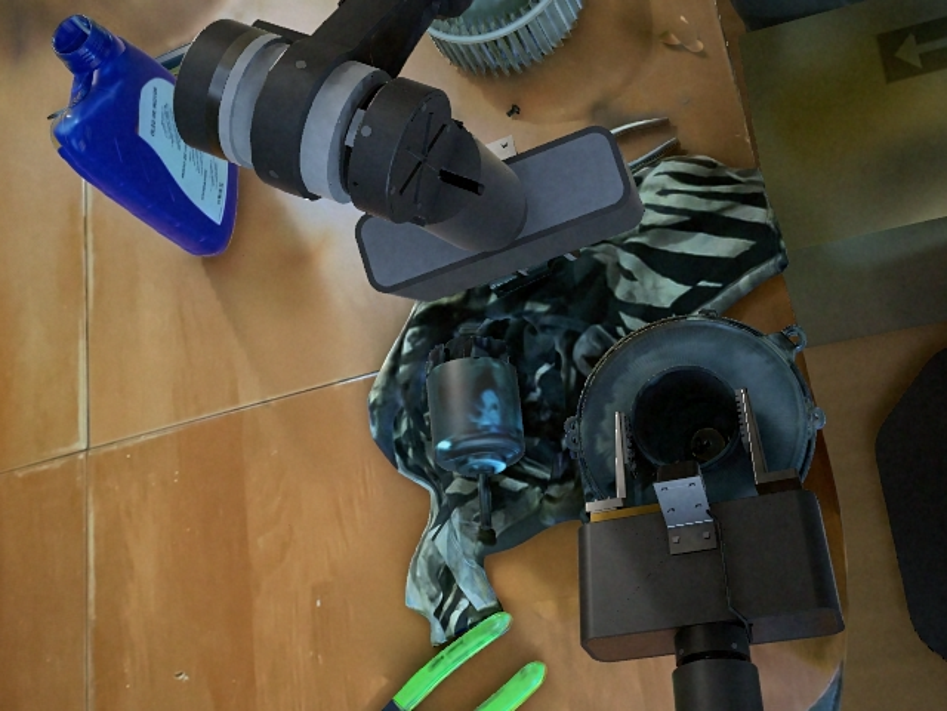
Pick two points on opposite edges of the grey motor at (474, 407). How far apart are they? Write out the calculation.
Real size ≈ 14.0 cm
Opposite edges: (467, 335), (487, 529)
Size in the image = √((487 − 467)² + (529 − 335)²) = 195 px
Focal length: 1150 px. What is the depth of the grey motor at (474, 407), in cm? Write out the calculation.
Distance = focal length × real size / size in the image = 1150 × 14.0 / 195 = 82.6 cm
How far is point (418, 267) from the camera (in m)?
0.609
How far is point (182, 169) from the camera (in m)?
0.960
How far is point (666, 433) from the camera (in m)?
0.823
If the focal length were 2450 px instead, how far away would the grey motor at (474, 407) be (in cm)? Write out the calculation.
Distance = focal length × real size / size in the image = 2450 × 14.0 / 195 = 175.9 cm
